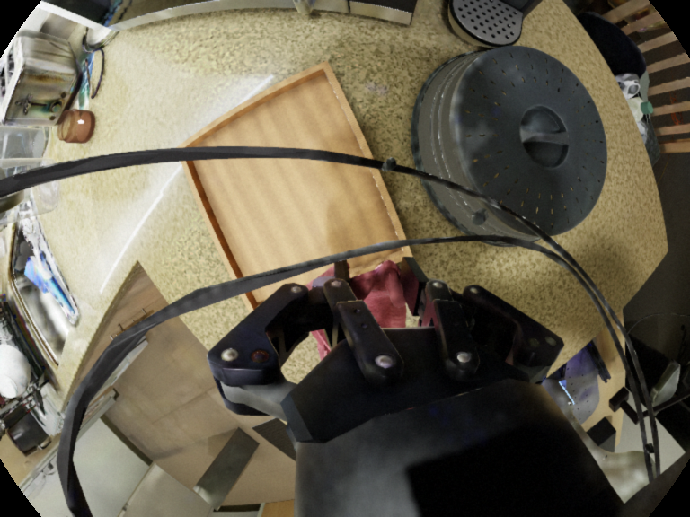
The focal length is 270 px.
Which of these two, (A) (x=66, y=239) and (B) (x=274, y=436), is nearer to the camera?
(A) (x=66, y=239)

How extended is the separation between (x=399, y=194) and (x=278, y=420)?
175.6cm

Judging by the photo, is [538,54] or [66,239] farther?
[66,239]

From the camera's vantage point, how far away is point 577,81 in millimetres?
182

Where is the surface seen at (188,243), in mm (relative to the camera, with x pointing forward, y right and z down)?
(353, -227, -21)

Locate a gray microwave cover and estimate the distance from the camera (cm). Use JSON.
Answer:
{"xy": [552, 142], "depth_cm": 21.5}

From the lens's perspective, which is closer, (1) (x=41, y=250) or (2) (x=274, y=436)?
(1) (x=41, y=250)

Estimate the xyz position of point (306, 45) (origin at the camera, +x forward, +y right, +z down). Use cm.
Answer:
(27.3, -4.8, -27.0)

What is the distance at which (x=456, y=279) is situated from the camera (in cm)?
33.8

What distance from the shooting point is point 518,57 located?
187mm

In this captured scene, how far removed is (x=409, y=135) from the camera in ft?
0.973

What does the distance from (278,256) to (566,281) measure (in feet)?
1.394

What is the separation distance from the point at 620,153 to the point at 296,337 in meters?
0.534

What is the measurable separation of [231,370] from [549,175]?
306 mm

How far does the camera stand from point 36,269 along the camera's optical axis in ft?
1.254

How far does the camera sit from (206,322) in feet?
1.264

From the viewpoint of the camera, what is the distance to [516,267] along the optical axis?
0.327m

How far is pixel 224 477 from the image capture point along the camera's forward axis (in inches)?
47.80
